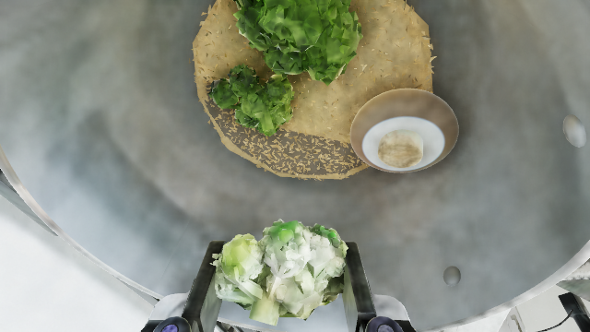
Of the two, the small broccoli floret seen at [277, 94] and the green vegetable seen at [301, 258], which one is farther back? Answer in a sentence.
Seen from the camera, of the small broccoli floret seen at [277, 94] and the green vegetable seen at [301, 258] the further one is the small broccoli floret.

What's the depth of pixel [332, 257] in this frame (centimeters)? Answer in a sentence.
In this image, the depth of pixel [332, 257] is roughly 11.8 cm.

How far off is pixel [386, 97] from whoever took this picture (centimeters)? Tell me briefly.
Pixel [386, 97] is at a depth of 15.2 cm.

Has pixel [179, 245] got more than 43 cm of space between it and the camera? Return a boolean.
False

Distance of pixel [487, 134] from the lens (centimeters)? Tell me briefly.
The range from the camera to pixel [487, 134] is 14.8 cm.

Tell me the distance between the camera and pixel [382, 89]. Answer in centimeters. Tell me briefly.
In camera coordinates, pixel [382, 89] has a depth of 17.2 cm.

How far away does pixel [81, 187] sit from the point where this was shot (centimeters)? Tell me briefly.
Pixel [81, 187] is at a depth of 13.2 cm.

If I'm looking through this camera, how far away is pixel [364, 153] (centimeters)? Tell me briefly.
In camera coordinates, pixel [364, 153] has a depth of 17.5 cm.

